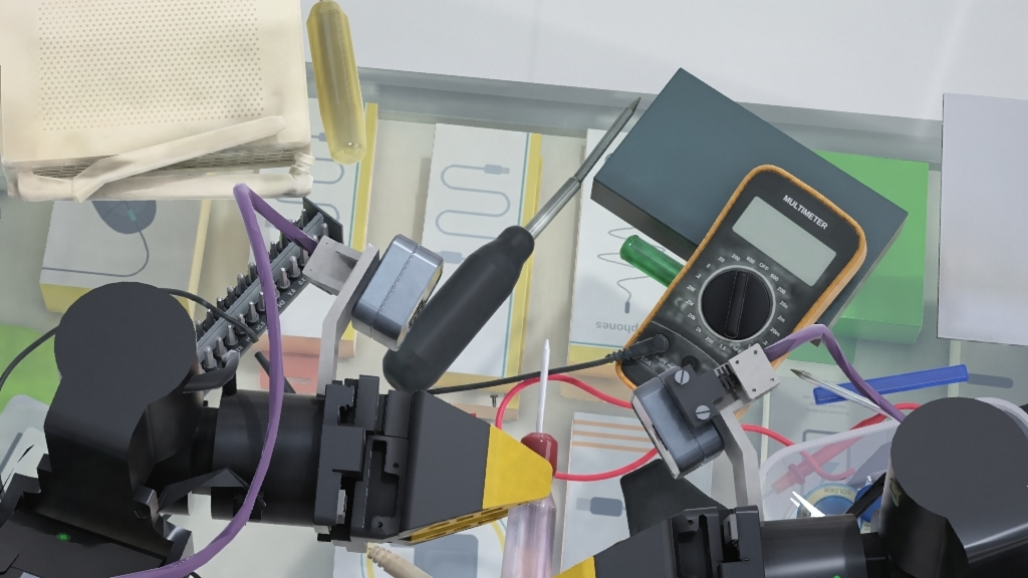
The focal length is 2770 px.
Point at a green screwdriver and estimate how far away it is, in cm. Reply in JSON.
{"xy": [669, 270], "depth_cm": 149.1}
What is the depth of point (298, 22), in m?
1.525
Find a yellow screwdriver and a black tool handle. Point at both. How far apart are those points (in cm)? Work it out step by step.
Yellow screwdriver: pixel (342, 107), depth: about 151.3 cm
Black tool handle: pixel (466, 313), depth: about 145.7 cm
Gap in the image plane: about 13.1 cm
Depth gap = 151.3 - 145.7 = 5.6 cm
Straight-line distance = sqrt(gap in the image plane^2 + depth gap^2) = sqrt(13.1^2 + 5.6^2) = 14.2 cm
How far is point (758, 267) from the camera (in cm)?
144.5
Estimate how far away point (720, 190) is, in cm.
149.8
